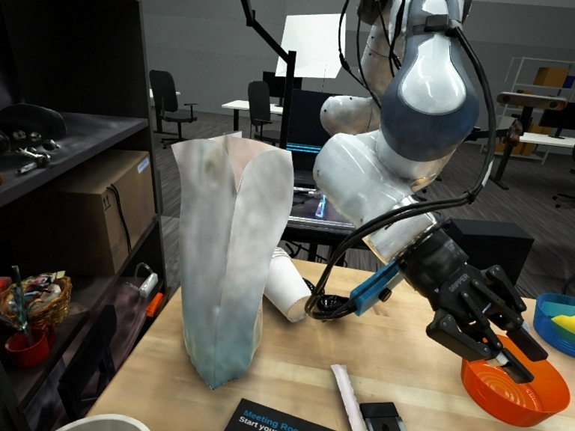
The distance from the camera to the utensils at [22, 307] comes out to 65 cm.
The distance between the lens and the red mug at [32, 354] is 66 cm.
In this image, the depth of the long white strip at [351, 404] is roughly 38 cm.
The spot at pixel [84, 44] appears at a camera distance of 107 cm.
